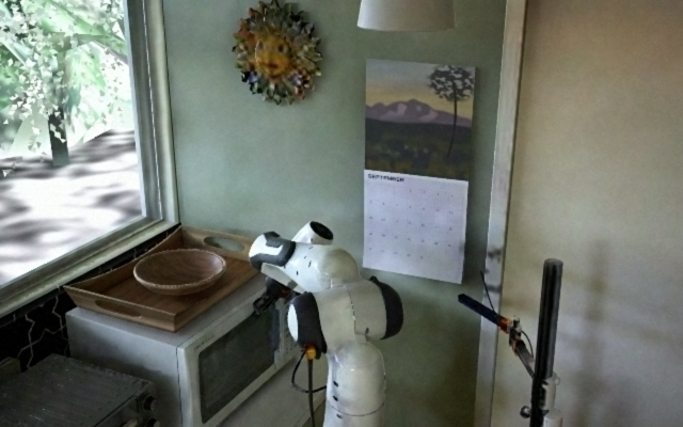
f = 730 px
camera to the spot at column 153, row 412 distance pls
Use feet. 5.6
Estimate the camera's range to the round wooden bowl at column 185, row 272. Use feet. 6.9
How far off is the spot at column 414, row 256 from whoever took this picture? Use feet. 6.9
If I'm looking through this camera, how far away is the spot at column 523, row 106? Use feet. 6.2
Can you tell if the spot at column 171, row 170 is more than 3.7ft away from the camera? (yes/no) yes
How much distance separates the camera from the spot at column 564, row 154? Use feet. 6.1
